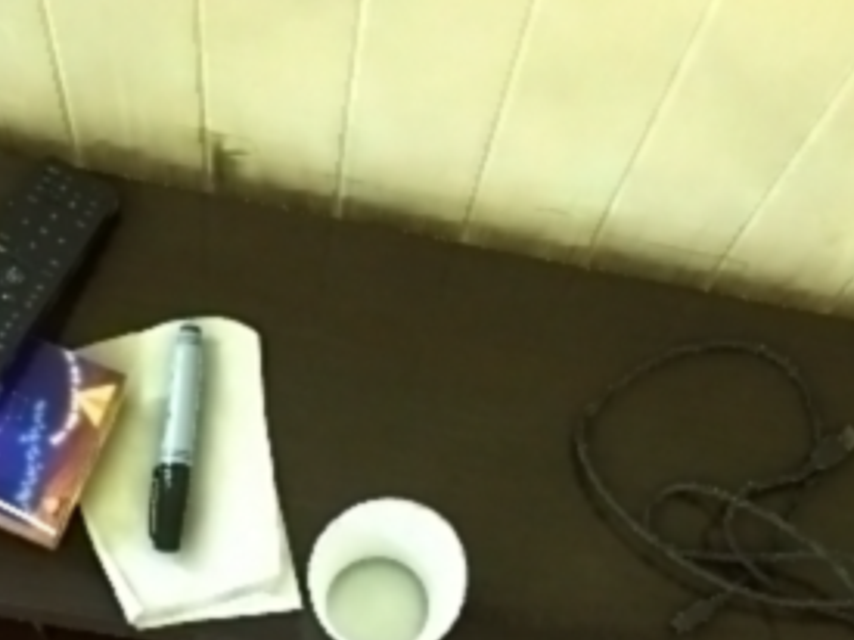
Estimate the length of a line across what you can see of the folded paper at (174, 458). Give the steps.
Physical size ≈ 17.6 cm
Edges: (153, 329), (200, 618)
Size in pixels = √((200 − 153)² + (618 − 329)²) = 293 px
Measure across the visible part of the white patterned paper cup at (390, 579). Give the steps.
Physical size ≈ 8.9 cm
Edges: (311, 579), (465, 579)
Size in pixels = 465 − 311 = 154 px
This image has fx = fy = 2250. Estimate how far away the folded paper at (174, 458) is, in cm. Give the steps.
Depth = focal length × physical size ÷ size in pixels = 2250 × 17.6 ÷ 293 = 135.2 cm
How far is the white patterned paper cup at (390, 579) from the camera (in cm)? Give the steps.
Depth = focal length × physical size ÷ size in pixels = 2250 × 8.9 ÷ 154 = 130.0 cm
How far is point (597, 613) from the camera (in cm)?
137.9
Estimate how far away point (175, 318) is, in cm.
135.5
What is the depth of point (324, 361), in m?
1.368
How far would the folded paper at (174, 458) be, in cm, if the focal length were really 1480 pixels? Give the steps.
Depth = focal length × physical size ÷ size in pixels = 1480 × 17.6 ÷ 293 = 88.9 cm
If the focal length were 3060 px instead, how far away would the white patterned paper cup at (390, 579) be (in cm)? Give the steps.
Depth = focal length × physical size ÷ size in pixels = 3060 × 8.9 ÷ 154 = 176.8 cm
